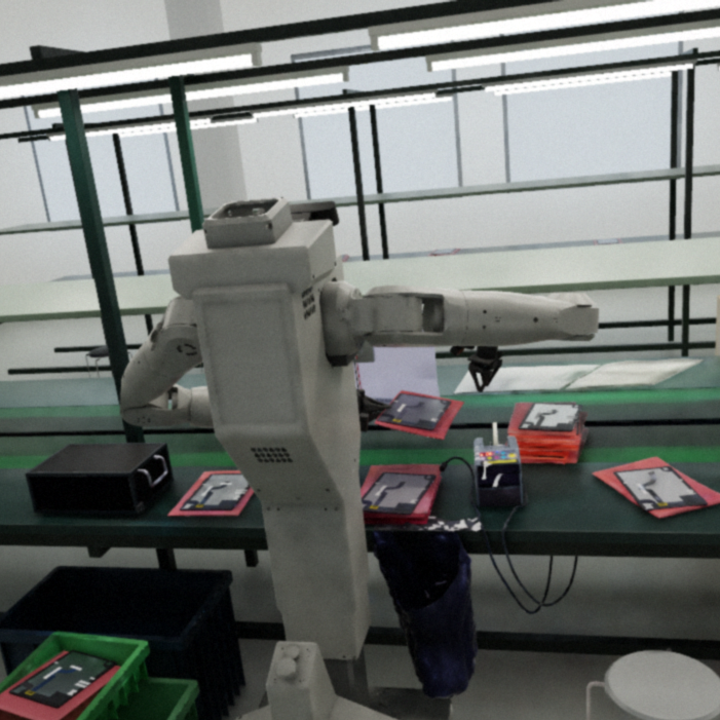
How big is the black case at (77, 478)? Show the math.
Real size ≈ 39.7 cm
Endpoints: (26, 478), (173, 478)
Size in the image = 173 - 26 = 147 px
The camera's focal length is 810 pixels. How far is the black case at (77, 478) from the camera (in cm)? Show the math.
Distance from the camera = focal length × real size / size in the image = 810 × 39.7 / 147 = 218.8 cm
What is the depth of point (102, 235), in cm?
227.0
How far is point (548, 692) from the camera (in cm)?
243.2
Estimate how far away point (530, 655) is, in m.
2.608
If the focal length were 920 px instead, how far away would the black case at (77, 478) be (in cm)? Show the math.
Distance from the camera = focal length × real size / size in the image = 920 × 39.7 / 147 = 248.5 cm
